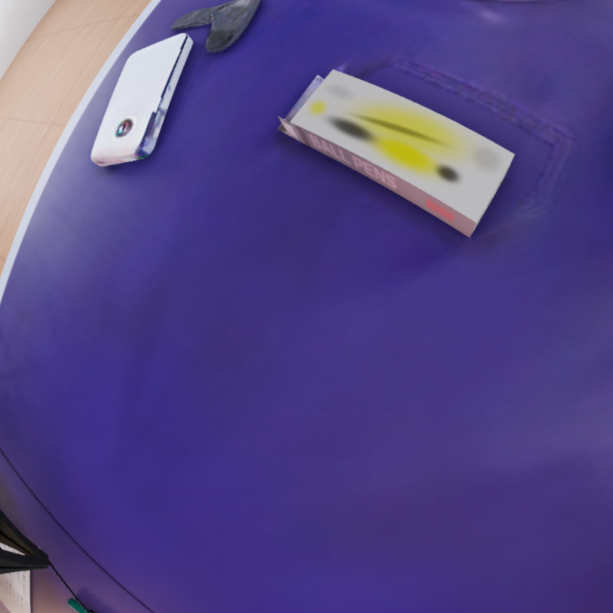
The dark grey v-shaped slab located at (219, 38) is at a depth of 0.30 meters.
Looking through the camera, the cardboard pen box located at (390, 147) is about 0.22 meters away.
The photo places point (148, 143) at a depth of 0.30 meters.
The camera sees the white rounded slab located at (145, 94) at a depth of 0.30 meters.
The camera is separated from point (442, 173) by 0.21 meters.
A string stretched from the white rounded slab located at (145, 94) to the cardboard pen box located at (390, 147) would measure 0.25 meters.
